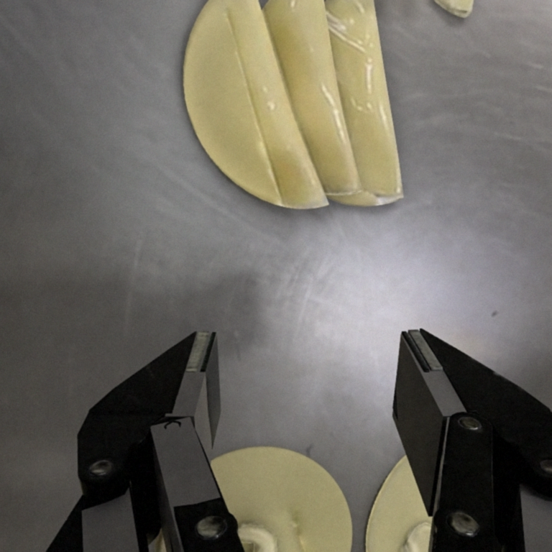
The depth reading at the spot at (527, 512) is 0.082 m.
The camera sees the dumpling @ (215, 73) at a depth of 0.192 m.
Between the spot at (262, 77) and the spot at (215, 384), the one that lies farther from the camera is the spot at (262, 77).
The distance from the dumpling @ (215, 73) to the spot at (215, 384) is 0.126 m.
